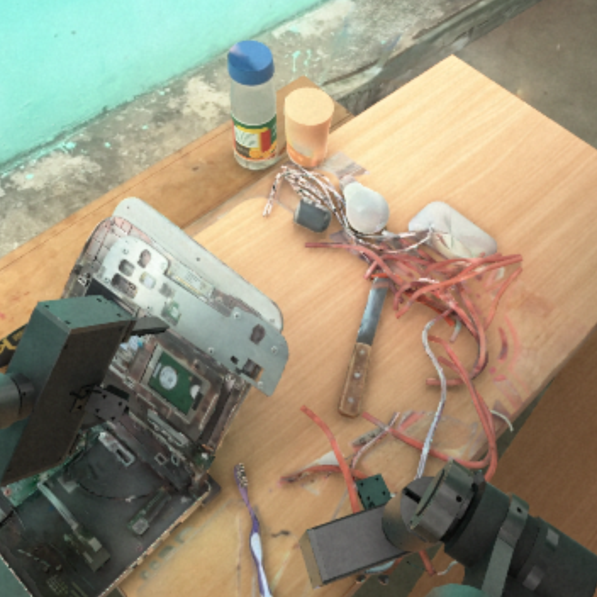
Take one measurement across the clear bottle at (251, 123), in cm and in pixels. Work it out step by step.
True size ~ 8.2 cm
Opposite edges: (232, 125), (276, 121)
Size in the image = sqrt((276 - 232)**2 + (125 - 121)**2) = 44 px
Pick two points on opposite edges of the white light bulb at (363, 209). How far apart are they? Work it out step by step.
True size ~ 7.2 cm
Opposite edges: (344, 196), (386, 224)
Size in the image = sqrt((386 - 344)**2 + (224 - 196)**2) = 50 px
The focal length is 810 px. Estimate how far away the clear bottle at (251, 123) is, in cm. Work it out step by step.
Depth = focal length * true size / size in the image = 810 * 8.2 / 44 = 151.0 cm
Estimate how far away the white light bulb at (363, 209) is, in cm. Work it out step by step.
Depth = focal length * true size / size in the image = 810 * 7.2 / 50 = 116.6 cm
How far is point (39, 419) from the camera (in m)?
0.711
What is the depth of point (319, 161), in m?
1.195
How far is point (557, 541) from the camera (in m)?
0.550
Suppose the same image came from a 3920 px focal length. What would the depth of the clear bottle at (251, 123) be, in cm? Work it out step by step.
Depth = focal length * true size / size in the image = 3920 * 8.2 / 44 = 730.5 cm
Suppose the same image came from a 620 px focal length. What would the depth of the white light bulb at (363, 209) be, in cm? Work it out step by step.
Depth = focal length * true size / size in the image = 620 * 7.2 / 50 = 89.3 cm
